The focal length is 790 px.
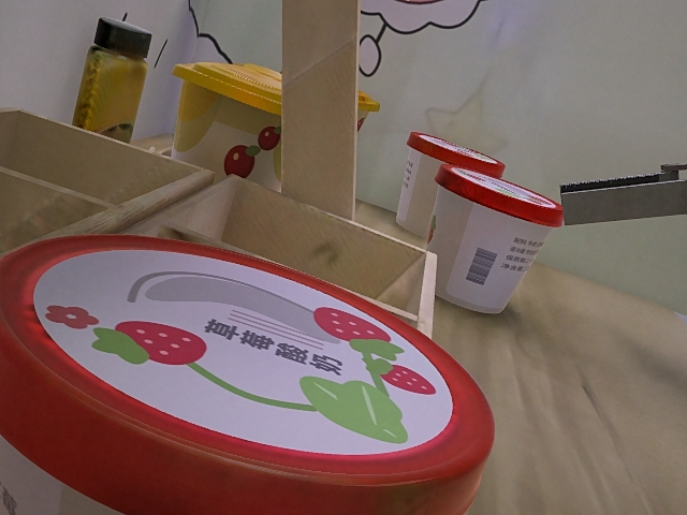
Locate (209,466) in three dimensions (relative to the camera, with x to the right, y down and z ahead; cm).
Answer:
(-1.8, 2.8, 10.7)

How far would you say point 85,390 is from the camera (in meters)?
0.115

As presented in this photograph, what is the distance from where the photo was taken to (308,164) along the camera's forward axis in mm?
473

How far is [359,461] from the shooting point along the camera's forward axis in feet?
0.397

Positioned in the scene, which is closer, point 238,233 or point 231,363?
point 231,363

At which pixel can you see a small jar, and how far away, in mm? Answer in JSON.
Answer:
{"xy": [102, 97], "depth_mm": 584}

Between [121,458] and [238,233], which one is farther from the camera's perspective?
[238,233]

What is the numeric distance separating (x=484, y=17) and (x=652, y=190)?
13.50 inches

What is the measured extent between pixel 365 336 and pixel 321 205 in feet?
1.009

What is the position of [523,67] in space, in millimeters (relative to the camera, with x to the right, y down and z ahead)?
(181, -192, 796)

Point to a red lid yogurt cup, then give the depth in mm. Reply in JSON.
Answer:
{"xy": [479, 236], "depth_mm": 562}

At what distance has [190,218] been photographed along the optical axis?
1.282ft

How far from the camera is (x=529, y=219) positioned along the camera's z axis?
55.1 cm

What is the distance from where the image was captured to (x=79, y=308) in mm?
140

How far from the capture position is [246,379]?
0.135 m

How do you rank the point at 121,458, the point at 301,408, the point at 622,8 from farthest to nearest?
the point at 622,8
the point at 301,408
the point at 121,458

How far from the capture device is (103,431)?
0.108m

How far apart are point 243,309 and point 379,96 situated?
0.688 metres

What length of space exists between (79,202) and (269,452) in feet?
0.849
